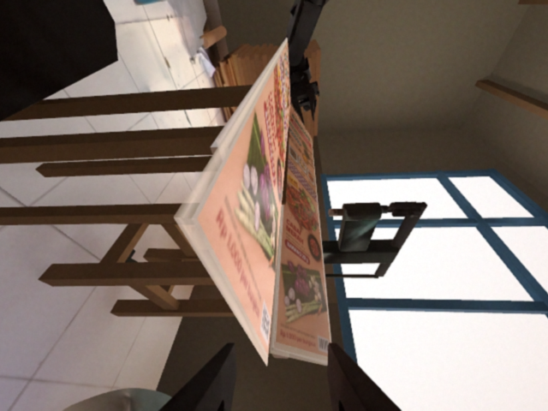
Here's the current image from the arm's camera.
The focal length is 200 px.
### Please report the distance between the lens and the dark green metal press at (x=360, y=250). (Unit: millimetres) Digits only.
531

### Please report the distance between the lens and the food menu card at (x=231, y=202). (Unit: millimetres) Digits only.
67

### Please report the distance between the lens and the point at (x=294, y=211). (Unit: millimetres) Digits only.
332

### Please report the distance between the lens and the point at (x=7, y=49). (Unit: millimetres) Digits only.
326

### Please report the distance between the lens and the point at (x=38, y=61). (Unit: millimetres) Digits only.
361

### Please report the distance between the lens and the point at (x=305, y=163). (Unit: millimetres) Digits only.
476

